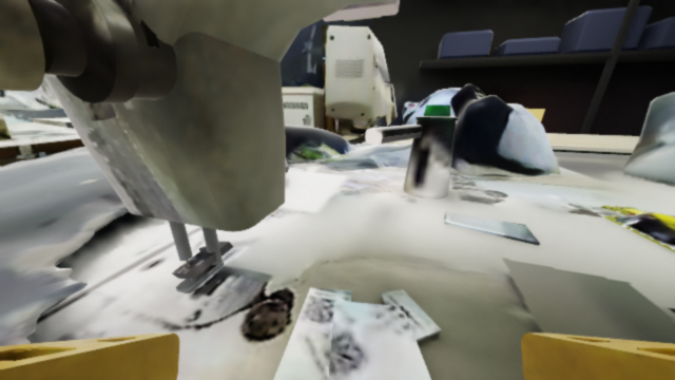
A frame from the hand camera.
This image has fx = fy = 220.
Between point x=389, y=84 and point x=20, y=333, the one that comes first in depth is point x=20, y=333.
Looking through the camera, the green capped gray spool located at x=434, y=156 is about 293 mm away.
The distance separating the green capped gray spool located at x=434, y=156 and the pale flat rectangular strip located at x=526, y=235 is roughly 131 mm.
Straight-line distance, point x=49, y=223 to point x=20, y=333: 151 mm.
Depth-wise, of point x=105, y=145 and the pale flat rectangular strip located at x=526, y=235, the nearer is point x=105, y=145.
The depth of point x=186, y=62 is 71 mm.
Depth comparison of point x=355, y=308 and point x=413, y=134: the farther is point x=413, y=134.
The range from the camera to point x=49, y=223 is 191 mm.
